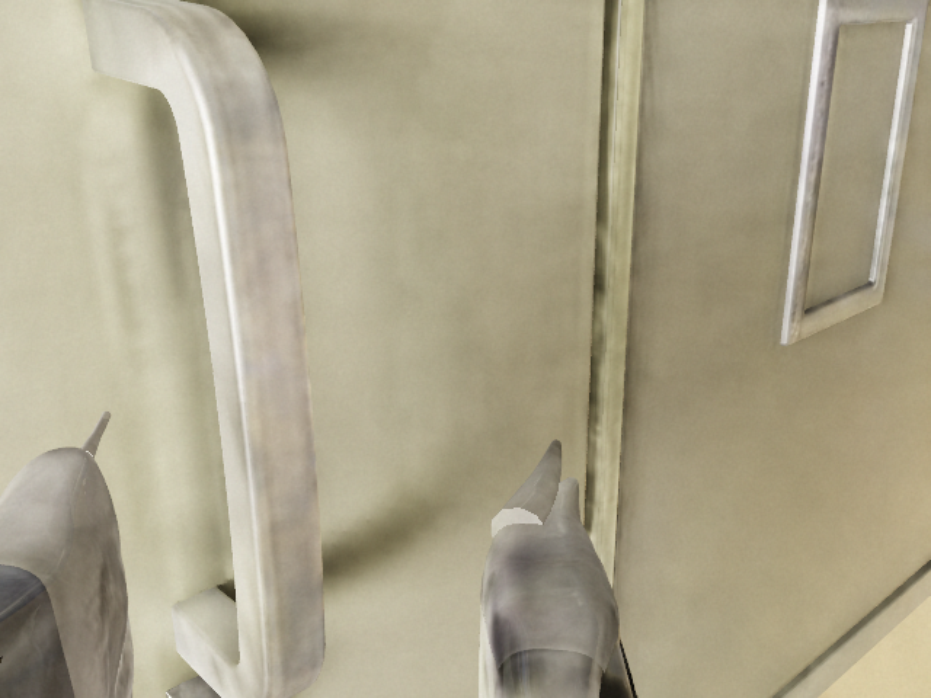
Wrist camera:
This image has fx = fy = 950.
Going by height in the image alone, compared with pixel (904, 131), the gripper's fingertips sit lower.
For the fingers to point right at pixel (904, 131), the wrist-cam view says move up.
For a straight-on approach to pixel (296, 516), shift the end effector 7 millimeters to the left and 11 millimeters down.
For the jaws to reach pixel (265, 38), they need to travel 14 millimeters to the left, 43 millimeters up and 52 millimeters forward.
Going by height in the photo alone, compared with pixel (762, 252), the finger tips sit lower.
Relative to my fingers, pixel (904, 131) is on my right.
